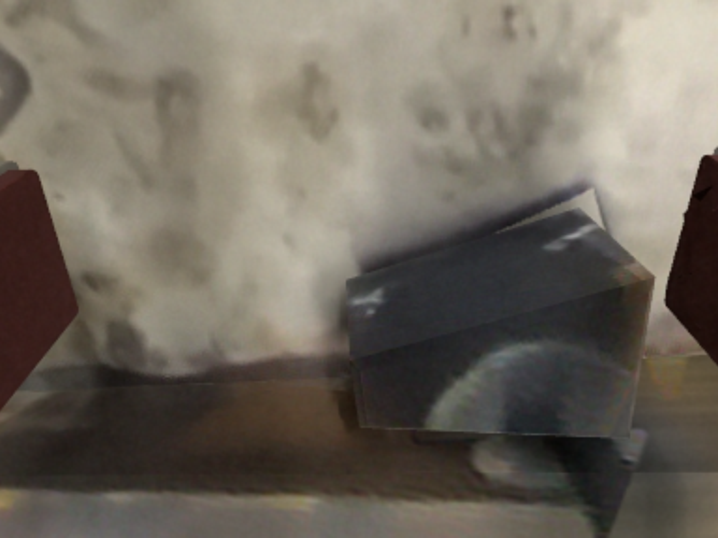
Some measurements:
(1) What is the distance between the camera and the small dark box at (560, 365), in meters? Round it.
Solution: The depth is 0.10 meters.
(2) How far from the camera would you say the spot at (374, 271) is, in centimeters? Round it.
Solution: It's 12 centimeters away.
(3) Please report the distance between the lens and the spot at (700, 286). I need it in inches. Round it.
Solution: Maybe 3 inches.
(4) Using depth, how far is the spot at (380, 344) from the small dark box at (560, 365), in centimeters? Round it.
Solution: It's about 3 centimeters.
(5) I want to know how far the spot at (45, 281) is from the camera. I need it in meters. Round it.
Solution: Close to 0.07 meters.
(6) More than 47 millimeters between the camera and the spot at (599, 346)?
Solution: Yes.
